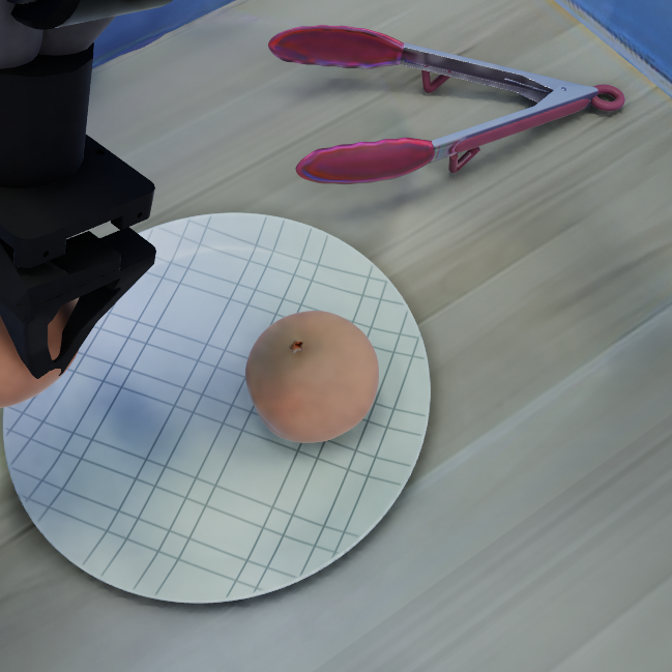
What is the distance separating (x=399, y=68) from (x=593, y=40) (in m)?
0.149

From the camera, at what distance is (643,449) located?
51.1 centimetres

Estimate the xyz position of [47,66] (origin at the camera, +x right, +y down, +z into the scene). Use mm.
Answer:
(-99, -92, 306)

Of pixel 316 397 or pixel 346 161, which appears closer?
pixel 316 397

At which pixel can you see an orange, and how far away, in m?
(328, 360), 0.473 m

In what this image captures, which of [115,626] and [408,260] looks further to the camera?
[408,260]

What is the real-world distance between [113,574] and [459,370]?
22.9cm

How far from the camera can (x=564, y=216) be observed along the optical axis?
1.946 ft

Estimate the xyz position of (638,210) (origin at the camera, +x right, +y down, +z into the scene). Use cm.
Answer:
(20.0, -8.3, 59.3)

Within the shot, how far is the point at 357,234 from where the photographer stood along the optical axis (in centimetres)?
59.2

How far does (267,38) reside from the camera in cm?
68.6

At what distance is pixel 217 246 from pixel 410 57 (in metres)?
0.194

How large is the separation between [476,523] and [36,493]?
24.6 centimetres

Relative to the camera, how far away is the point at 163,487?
507 mm

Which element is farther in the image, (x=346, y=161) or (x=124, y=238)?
(x=346, y=161)

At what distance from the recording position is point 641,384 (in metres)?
0.531

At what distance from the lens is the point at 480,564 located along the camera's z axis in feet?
1.583

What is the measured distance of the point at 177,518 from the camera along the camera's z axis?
0.498 metres
